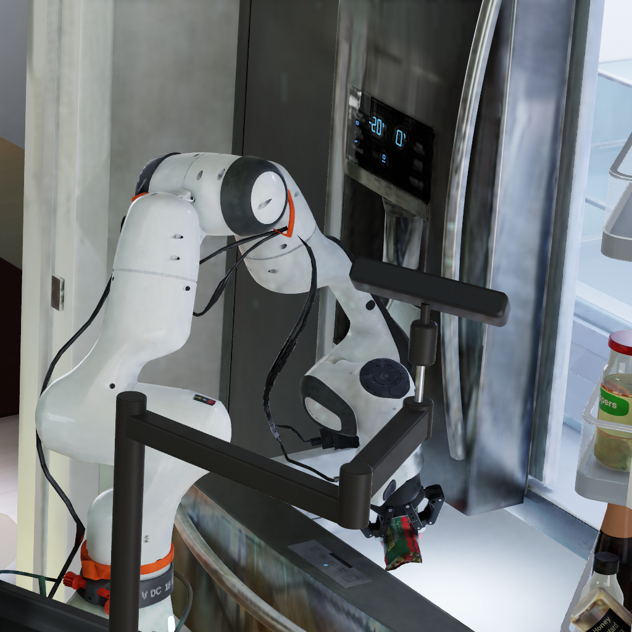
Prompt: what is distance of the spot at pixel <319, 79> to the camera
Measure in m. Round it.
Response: 4.1 metres.

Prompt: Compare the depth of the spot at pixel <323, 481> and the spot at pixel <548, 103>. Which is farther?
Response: The spot at pixel <548, 103>.

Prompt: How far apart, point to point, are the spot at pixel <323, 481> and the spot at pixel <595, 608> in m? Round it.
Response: 0.5 metres.

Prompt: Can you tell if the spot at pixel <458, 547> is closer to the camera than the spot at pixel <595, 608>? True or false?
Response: False.

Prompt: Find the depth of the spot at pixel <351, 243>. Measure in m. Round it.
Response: 3.9 metres.

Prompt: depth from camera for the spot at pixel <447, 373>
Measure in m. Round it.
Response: 3.6 metres.

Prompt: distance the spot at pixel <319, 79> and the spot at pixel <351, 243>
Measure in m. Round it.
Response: 0.3 metres.

